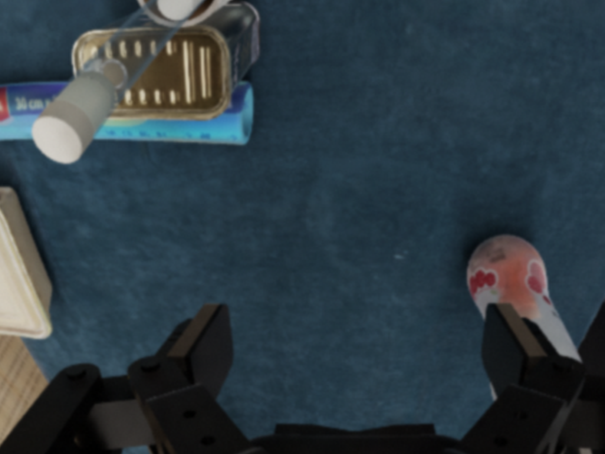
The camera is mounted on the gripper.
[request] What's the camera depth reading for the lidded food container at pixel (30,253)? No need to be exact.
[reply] 44 cm
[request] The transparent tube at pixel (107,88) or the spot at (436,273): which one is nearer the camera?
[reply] The transparent tube at pixel (107,88)
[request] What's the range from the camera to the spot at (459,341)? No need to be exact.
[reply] 48 cm
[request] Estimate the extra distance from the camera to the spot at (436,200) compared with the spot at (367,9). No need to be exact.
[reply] 8 cm
